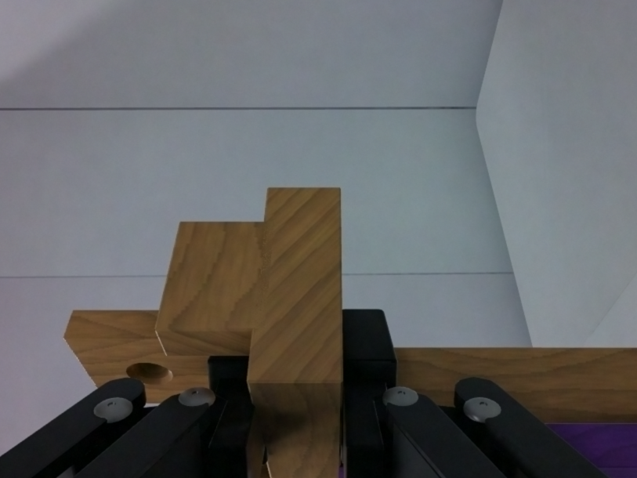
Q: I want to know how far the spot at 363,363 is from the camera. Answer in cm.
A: about 8.1 cm
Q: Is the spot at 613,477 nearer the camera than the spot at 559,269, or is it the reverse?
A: the spot at 613,477
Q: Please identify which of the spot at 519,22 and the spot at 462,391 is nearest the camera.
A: the spot at 462,391
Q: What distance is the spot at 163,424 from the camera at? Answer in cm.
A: about 6.8 cm
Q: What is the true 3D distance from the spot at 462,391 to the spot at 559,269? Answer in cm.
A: about 72.8 cm
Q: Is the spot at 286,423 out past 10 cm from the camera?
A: no
